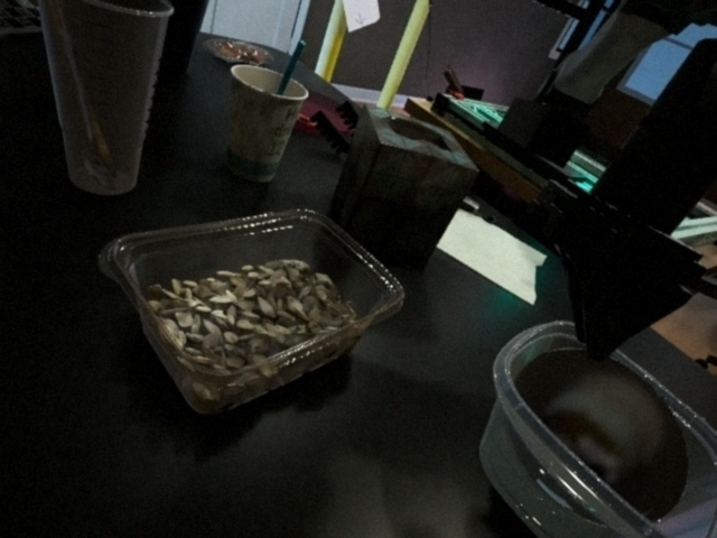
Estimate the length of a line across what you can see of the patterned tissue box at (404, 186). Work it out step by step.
True size ≈ 16.5 cm
Opposite edges: (380, 258), (426, 123)
Size in pixels = √((426 - 380)² + (258 - 123)²) = 143 px
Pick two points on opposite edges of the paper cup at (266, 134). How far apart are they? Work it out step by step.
True size ≈ 13.3 cm
Opposite edges: (264, 181), (270, 70)
Size in pixels = √((270 - 264)² + (181 - 70)²) = 111 px
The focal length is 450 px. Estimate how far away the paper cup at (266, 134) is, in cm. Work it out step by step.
Depth = focal length · true size / size in pixels = 450 · 13.3 / 111 = 53.9 cm
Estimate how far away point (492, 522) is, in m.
0.302
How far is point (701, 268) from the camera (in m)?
0.275
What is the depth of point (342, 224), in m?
0.497
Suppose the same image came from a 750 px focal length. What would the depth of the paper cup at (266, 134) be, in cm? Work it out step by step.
Depth = focal length · true size / size in pixels = 750 · 13.3 / 111 = 89.9 cm
